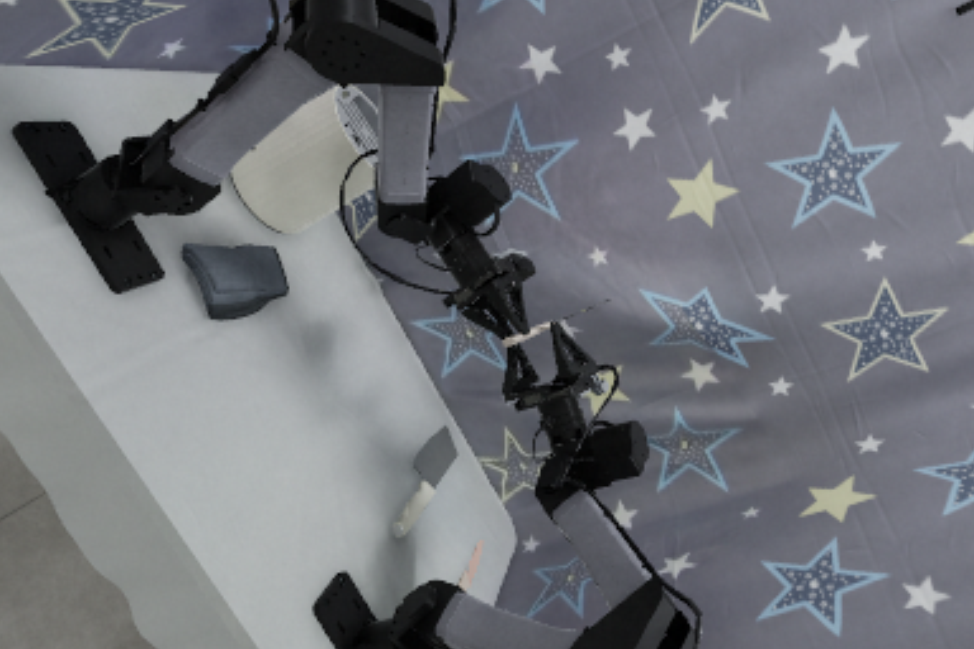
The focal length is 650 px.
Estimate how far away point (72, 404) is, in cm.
64.2
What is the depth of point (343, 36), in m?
0.551
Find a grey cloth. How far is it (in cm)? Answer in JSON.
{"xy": [221, 280], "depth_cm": 80.6}
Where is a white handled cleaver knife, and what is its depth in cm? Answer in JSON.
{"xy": [435, 457], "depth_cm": 112.4}
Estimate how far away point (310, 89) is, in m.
0.611
